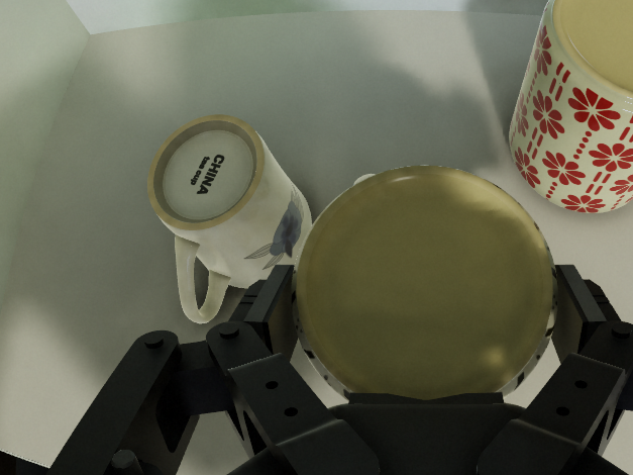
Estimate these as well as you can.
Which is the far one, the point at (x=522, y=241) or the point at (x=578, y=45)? point at (x=578, y=45)
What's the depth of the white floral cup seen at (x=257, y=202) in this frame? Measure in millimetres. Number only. 197
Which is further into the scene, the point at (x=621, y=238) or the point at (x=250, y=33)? point at (x=250, y=33)
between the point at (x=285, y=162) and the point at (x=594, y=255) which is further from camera point at (x=285, y=162)
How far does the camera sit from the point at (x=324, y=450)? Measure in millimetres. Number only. 75
